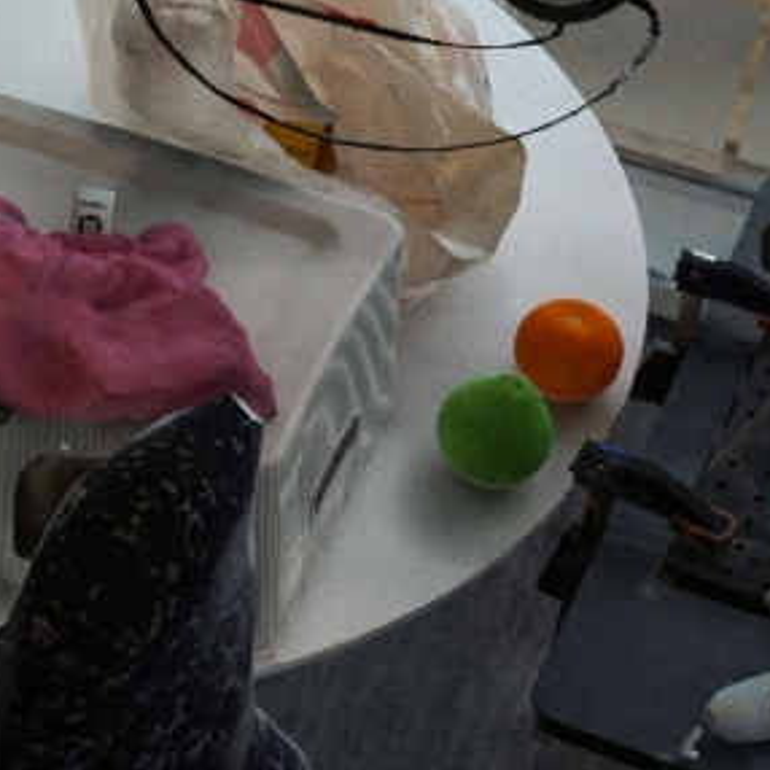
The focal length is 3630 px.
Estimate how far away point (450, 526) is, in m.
2.40
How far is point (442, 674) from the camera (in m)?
3.39
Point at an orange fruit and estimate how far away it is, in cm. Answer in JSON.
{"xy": [566, 354], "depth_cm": 246.3}
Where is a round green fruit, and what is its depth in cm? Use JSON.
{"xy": [502, 415], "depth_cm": 238.6}
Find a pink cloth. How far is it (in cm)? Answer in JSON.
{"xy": [144, 340], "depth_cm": 220.9}
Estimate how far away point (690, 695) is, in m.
2.22
